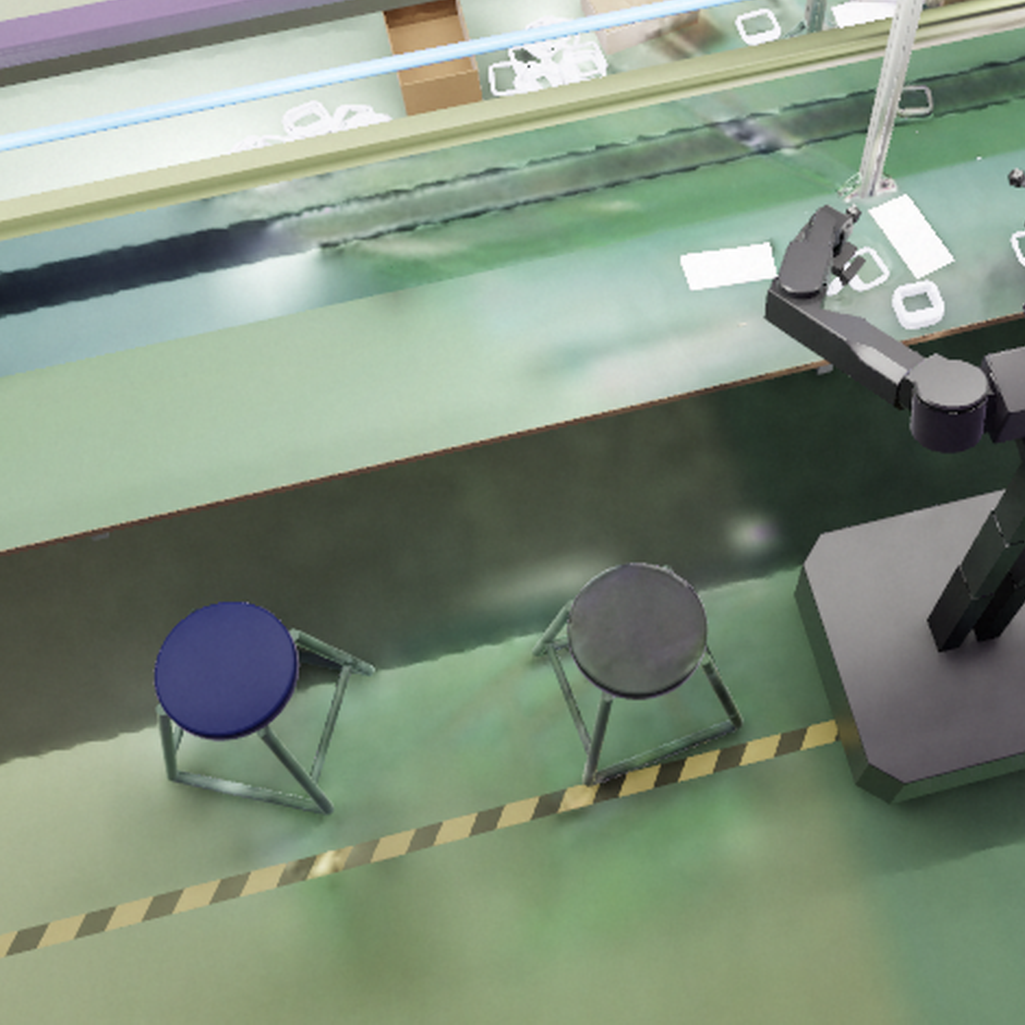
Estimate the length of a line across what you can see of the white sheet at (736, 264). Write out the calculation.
Actual span ≈ 18.8 cm
Endpoints: (684, 273), (772, 259)
Span in pixels = √((772 - 684)² + (273 - 259)²) = 89 px
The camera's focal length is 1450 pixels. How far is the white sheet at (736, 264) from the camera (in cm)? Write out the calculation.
Distance from the camera = focal length × actual span / span in pixels = 1450 × 18.8 / 89 = 306.3 cm
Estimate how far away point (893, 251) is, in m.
3.06
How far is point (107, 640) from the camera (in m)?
3.54
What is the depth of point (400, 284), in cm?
304.4
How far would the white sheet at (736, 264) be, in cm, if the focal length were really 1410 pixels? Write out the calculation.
Distance from the camera = focal length × actual span / span in pixels = 1410 × 18.8 / 89 = 297.8 cm
